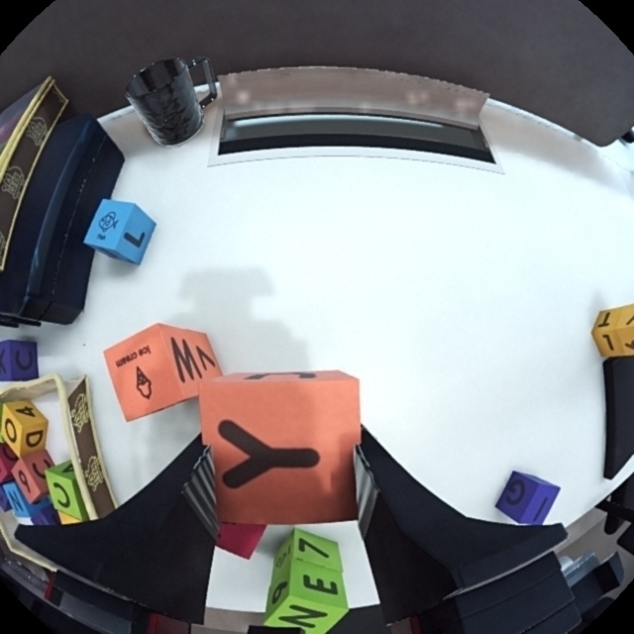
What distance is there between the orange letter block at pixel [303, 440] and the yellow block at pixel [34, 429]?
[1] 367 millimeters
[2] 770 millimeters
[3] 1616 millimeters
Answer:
1
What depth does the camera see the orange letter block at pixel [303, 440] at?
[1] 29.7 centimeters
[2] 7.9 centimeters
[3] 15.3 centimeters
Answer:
2
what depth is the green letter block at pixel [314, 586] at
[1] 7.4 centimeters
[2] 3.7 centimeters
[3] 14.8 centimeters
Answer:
3
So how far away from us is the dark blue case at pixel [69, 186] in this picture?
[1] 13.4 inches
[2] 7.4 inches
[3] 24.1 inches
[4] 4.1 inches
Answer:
2
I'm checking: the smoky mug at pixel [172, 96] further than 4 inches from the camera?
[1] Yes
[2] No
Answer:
1
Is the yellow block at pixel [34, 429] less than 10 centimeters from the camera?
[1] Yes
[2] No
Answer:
2
